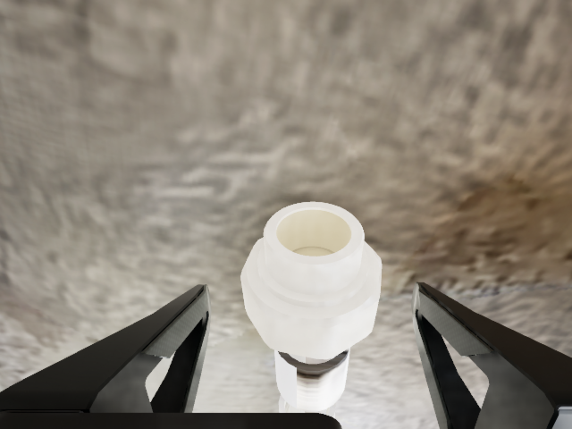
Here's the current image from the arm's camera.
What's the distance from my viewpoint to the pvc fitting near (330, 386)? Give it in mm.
194 mm or so.
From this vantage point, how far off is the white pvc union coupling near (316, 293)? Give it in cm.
It's 13.6 cm away.
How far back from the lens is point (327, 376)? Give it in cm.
Its depth is about 18.7 cm.
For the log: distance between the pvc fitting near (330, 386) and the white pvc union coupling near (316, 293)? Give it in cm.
roughly 8.8 cm
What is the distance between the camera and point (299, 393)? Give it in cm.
It's about 19.7 cm away.
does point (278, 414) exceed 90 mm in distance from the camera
No
